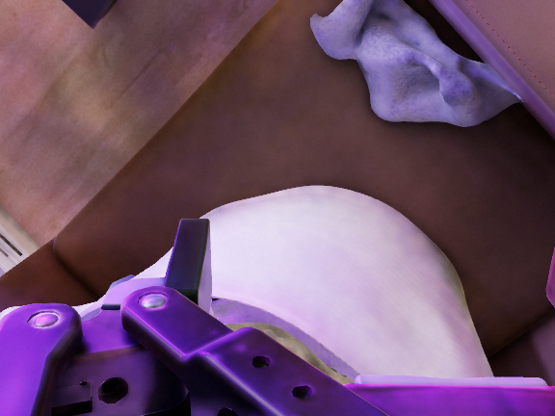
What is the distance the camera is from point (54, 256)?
850 millimetres

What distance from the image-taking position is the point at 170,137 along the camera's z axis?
77.4cm

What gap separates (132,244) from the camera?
815 millimetres

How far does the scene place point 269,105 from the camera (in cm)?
73.5

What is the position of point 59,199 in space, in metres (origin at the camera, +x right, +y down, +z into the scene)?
(-0.457, -0.017, 1.315)

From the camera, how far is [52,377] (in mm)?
98

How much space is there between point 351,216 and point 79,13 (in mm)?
730

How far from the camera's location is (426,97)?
0.674 m

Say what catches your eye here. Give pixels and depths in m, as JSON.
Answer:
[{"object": "crumpled rag", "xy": [425, 64], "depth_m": 0.613}]

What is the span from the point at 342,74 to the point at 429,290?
259 mm

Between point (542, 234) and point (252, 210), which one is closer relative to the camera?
point (252, 210)

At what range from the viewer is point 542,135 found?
0.722m

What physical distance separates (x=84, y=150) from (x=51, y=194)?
0.412 feet

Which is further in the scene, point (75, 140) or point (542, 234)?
point (75, 140)

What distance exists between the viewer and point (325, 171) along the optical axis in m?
0.743

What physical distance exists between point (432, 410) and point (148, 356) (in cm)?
4.9

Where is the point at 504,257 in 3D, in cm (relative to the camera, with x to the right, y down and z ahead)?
(26.2, 5.7, 75.1)

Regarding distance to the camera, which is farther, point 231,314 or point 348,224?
point 348,224
